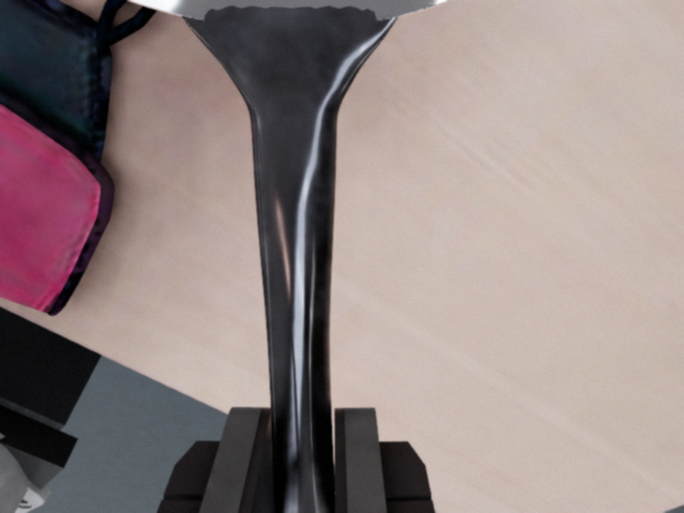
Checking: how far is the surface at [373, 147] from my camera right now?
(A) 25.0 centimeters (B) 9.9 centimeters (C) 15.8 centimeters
(A) 25.0 centimeters
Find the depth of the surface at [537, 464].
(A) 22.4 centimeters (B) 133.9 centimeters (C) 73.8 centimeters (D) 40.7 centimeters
(D) 40.7 centimeters
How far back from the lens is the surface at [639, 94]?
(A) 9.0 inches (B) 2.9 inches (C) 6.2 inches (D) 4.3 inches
(A) 9.0 inches
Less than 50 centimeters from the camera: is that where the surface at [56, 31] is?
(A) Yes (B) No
(A) Yes
